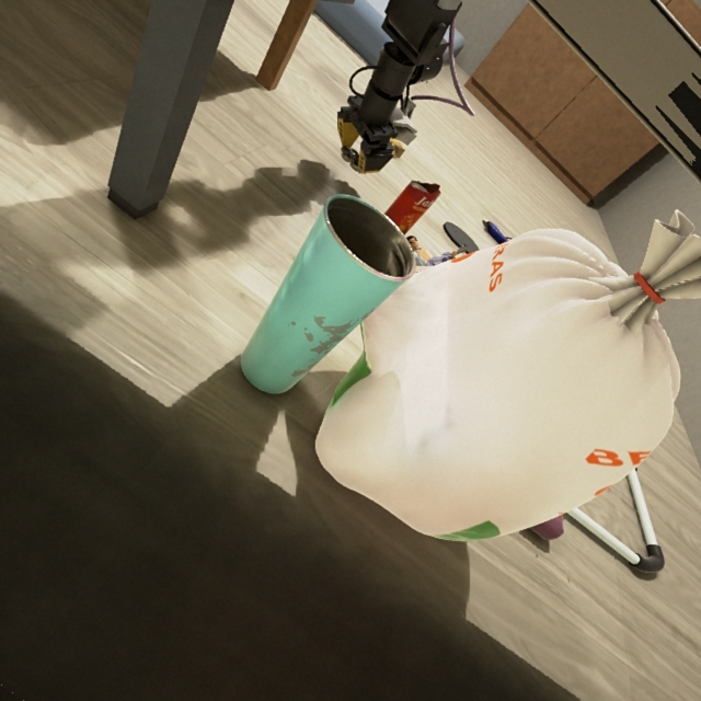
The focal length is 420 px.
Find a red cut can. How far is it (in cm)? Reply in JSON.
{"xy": [410, 213], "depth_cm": 76.9}
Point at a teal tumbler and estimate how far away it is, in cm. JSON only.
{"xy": [301, 308], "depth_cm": 36.3}
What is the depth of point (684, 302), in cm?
157.6
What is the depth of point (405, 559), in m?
0.446
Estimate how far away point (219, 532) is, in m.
0.355
